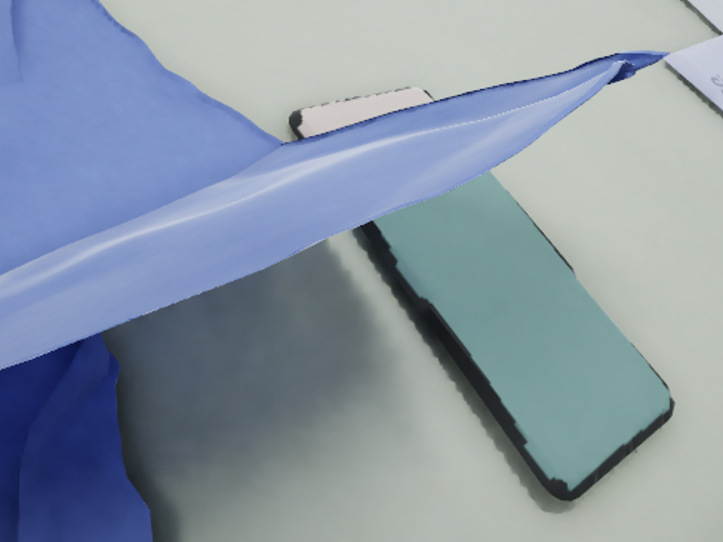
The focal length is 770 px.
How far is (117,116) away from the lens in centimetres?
26.4

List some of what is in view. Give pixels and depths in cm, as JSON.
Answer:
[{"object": "smartphone", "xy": [565, 357], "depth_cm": 26.6}]

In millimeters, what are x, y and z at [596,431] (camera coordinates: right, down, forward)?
(78, 53, 252)

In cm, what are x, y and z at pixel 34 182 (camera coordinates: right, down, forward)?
(-9.9, -2.7, 23.7)

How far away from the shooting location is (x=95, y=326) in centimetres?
12.5

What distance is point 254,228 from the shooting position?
0.15m

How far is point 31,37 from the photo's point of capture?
27.2 centimetres

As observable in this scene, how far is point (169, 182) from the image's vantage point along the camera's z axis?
25.2cm

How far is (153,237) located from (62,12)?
149mm

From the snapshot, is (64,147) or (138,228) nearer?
(138,228)

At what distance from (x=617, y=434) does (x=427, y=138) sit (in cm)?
13.3

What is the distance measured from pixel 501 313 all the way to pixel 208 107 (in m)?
0.13

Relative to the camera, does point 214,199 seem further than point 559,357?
No

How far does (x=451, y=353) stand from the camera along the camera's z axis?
0.834 ft

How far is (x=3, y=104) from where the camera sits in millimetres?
251

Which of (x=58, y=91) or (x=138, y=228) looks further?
(x=58, y=91)

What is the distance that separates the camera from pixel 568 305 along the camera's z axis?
11.12 inches

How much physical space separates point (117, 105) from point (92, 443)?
12.3 centimetres
